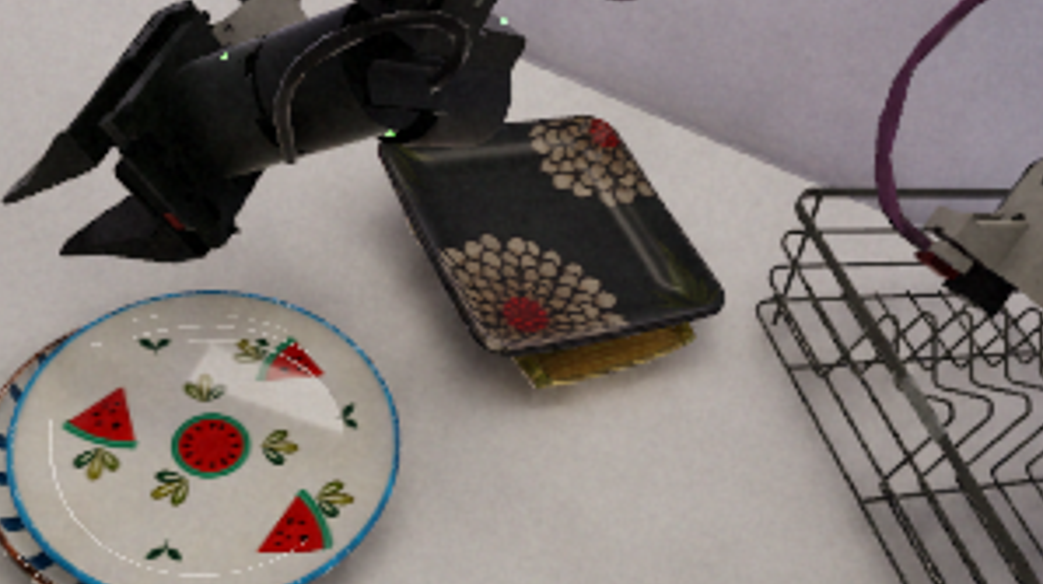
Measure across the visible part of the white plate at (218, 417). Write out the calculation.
True size ≈ 20.3 cm
Opposite edges: (7, 451), (402, 451)
Size in pixels = 402 − 7 = 395 px
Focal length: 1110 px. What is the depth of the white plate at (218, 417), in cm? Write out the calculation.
Distance from the camera = focal length × true size / size in pixels = 1110 × 20.3 / 395 = 57.0 cm
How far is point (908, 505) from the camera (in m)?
0.72
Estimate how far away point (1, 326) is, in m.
0.64
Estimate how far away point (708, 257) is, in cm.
84.5
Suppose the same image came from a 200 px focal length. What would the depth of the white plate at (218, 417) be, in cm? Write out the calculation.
Distance from the camera = focal length × true size / size in pixels = 200 × 20.3 / 395 = 10.3 cm
